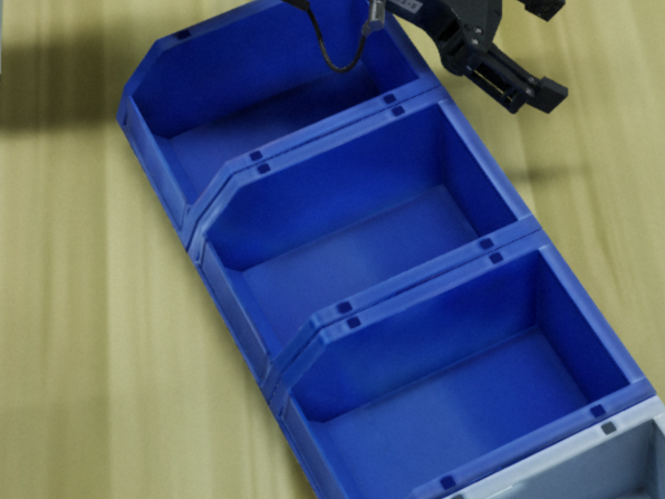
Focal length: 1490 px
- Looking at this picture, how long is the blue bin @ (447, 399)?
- 18cm.
